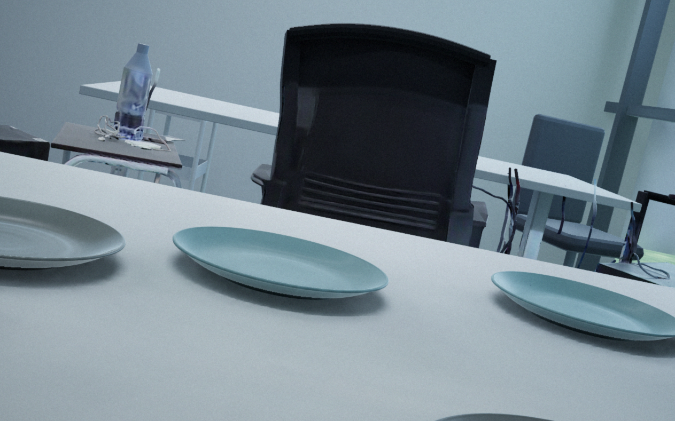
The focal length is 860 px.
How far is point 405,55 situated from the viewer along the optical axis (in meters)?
1.86

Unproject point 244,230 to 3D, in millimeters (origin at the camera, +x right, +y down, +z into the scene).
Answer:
(-86, 19, 797)

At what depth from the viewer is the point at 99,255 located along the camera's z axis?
598 mm

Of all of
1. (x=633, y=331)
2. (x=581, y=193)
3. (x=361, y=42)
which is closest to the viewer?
(x=633, y=331)

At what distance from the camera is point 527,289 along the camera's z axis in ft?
2.85

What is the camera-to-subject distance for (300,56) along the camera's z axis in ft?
6.37

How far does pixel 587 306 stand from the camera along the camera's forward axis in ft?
2.81

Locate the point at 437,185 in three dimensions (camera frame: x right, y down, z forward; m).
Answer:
(0.224, -0.055, 1.934)

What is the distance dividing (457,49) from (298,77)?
1.185 ft

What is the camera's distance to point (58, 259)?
569mm

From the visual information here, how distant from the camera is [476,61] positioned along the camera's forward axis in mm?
1861

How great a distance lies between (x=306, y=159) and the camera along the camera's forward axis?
196.8cm

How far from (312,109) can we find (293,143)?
90 millimetres

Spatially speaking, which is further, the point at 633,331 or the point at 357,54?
the point at 357,54

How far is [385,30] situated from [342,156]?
0.29m

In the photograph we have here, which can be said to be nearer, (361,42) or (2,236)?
(2,236)

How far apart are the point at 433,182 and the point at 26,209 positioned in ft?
4.30
